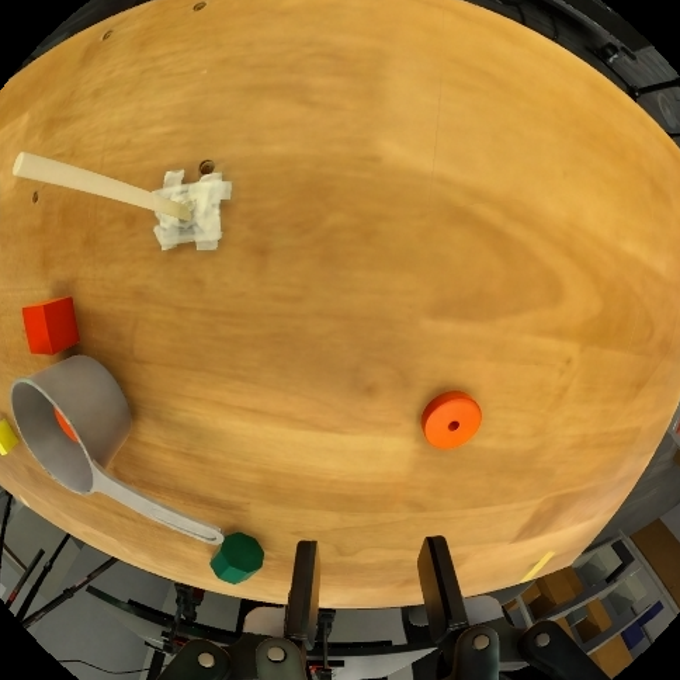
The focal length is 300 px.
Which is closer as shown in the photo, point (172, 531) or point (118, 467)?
point (118, 467)

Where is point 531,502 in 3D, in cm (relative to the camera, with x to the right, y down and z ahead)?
(18.1, 15.3, 20.8)

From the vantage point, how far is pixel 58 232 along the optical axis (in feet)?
0.419

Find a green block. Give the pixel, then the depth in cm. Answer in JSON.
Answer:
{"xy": [238, 558], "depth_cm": 18.3}

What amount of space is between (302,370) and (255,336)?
0.104ft

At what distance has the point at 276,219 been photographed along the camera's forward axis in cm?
13.5

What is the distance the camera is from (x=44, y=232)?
12.6 cm

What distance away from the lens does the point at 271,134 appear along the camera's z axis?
121 millimetres

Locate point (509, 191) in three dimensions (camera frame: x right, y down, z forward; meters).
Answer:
(0.092, -0.082, 0.129)

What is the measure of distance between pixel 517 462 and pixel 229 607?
1.973 m

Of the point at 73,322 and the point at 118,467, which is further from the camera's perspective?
the point at 118,467

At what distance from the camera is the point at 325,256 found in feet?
0.464

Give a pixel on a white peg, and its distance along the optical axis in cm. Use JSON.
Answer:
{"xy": [183, 210], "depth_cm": 12.0}

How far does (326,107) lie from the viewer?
0.382ft

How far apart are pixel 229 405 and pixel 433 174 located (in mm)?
172

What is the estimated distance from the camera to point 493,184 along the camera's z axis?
0.422 feet

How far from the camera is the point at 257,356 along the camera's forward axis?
15.7 centimetres

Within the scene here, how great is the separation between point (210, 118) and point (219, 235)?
6.8 cm

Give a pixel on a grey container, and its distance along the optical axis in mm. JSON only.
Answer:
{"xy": [72, 395], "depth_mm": 117}

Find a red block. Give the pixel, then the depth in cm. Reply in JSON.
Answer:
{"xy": [45, 336], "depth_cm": 12.0}

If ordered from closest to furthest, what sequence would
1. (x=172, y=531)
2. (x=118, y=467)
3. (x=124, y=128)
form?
(x=124, y=128) → (x=118, y=467) → (x=172, y=531)
